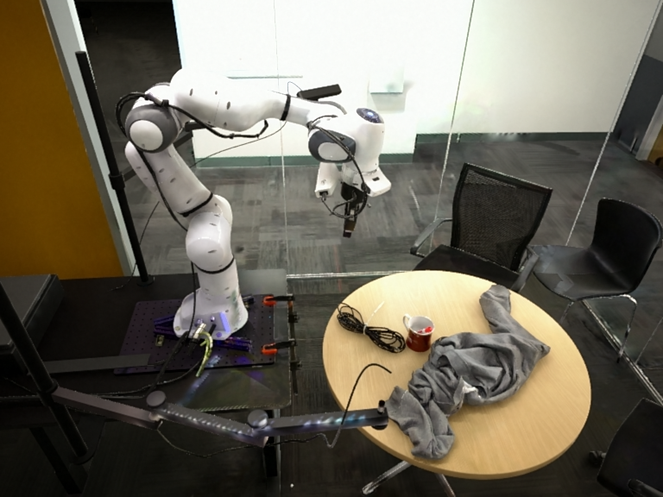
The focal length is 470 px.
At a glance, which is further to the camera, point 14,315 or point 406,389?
point 406,389

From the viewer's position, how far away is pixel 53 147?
8.056 ft

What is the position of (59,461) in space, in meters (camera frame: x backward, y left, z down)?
(-1.769, 1.026, 0.804)

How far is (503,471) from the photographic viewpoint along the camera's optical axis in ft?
4.311

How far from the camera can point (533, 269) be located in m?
2.246

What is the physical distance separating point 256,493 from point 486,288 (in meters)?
1.307

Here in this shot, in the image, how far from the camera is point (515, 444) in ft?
4.531

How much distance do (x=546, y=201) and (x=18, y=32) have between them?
2576 millimetres

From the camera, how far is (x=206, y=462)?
2.108 metres

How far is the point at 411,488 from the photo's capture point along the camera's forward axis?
79.84 inches

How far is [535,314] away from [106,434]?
199.6 centimetres

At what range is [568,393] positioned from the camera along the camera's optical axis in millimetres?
1533

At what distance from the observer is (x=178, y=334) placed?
1.398m

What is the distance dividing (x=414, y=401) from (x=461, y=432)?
16.3 cm

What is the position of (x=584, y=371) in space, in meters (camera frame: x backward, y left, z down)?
(-1.607, -0.869, 0.422)

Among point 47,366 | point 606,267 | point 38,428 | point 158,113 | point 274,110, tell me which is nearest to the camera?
point 158,113

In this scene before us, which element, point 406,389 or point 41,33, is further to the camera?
point 41,33
